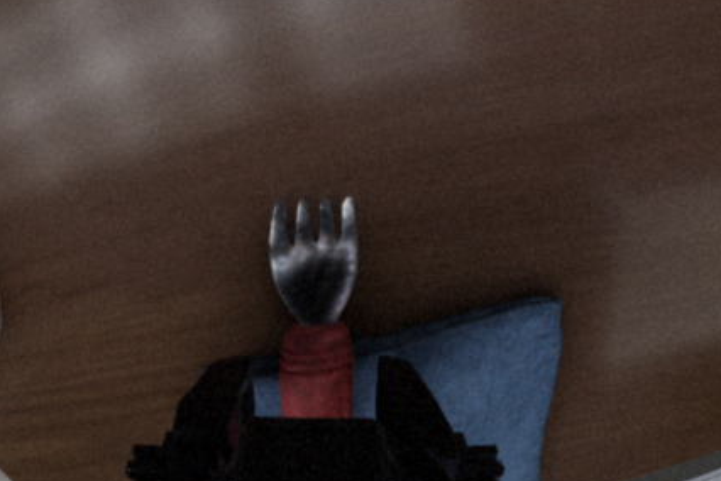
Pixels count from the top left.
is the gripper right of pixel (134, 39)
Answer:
yep
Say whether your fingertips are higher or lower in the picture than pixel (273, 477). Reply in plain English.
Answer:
The fingertips are higher in the picture.
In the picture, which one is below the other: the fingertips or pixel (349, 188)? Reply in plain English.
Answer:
The fingertips appear below pixel (349, 188) in the picture.
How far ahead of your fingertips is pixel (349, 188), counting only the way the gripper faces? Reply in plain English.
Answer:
Ignoring sideways offset, pixel (349, 188) is ahead of the fingertips along the approach axis by 0.6 in.
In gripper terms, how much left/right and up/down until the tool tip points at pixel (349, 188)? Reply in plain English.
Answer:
To line the gripper up with pixel (349, 188), it should move 0.4 in right and 2.4 in up.
